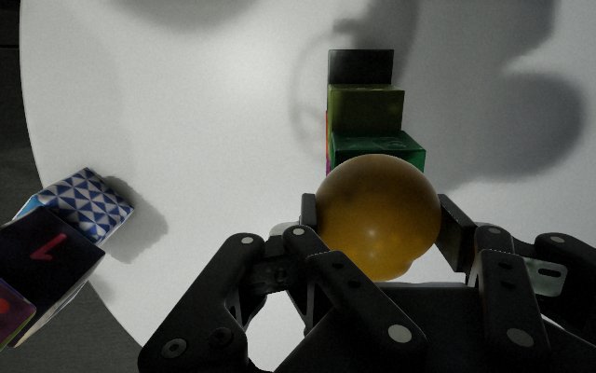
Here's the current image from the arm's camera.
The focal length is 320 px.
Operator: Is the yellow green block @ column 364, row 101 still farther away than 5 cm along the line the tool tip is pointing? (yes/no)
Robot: yes
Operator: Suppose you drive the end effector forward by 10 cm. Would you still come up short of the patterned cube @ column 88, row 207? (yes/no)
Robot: yes
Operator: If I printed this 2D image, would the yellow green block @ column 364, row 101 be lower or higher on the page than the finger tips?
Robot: higher
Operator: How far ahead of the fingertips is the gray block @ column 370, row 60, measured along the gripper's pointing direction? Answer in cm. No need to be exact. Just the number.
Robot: 15
